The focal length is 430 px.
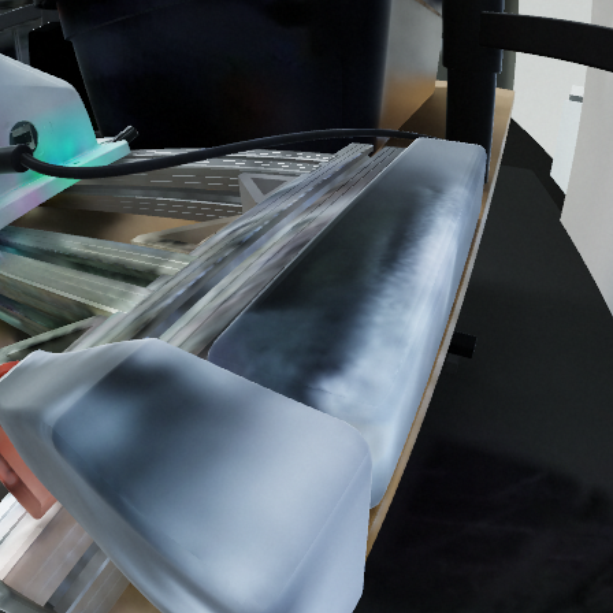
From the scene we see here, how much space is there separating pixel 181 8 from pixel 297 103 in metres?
0.127

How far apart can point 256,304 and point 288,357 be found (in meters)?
0.021

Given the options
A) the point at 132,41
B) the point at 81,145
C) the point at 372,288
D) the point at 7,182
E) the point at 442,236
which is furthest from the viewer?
the point at 132,41

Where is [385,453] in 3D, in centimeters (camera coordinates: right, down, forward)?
(1.6, 3.0, 8.4)

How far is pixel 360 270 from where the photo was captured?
4.30 inches

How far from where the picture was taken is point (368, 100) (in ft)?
1.011

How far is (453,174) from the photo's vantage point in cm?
17.1

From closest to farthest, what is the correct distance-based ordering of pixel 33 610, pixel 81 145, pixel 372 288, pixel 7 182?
pixel 33 610 → pixel 372 288 → pixel 7 182 → pixel 81 145

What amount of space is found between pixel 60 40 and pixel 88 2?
0.585 ft

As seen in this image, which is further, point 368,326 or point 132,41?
point 132,41

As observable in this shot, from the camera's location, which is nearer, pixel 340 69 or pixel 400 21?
pixel 340 69

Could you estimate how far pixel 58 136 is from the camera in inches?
9.28

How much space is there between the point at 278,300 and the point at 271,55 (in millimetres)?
267

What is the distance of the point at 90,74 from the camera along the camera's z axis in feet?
1.132

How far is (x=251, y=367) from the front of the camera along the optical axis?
0.085 meters

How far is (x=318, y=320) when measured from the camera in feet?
0.305

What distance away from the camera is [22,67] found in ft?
0.663

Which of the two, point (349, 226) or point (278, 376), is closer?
point (278, 376)

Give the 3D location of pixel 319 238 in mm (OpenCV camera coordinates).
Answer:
(4, -20, 126)

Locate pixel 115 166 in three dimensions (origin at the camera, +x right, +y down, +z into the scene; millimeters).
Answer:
(-87, -65, 178)

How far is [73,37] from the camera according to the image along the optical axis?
322 millimetres

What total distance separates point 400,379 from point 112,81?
0.403 metres

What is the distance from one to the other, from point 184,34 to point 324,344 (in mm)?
328
